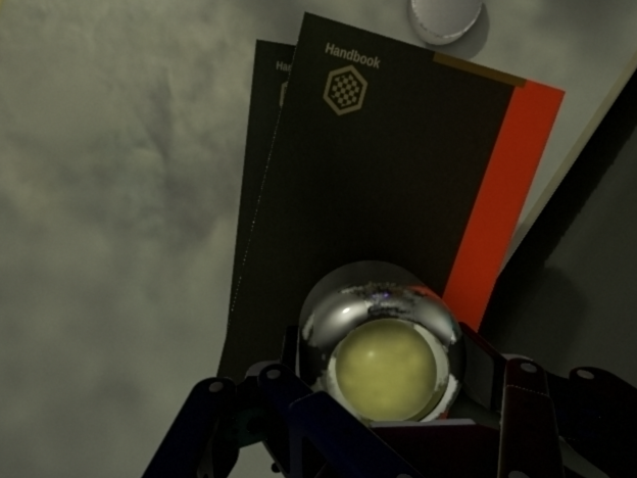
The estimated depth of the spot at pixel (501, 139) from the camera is 189 mm.
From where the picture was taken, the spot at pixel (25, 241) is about 317 mm away.
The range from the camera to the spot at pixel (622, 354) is 395 mm.
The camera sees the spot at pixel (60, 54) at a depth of 291 mm.
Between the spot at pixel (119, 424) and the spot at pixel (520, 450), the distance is 418 mm.
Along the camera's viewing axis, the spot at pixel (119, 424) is 354 mm out.
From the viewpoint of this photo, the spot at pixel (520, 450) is 72 mm away.
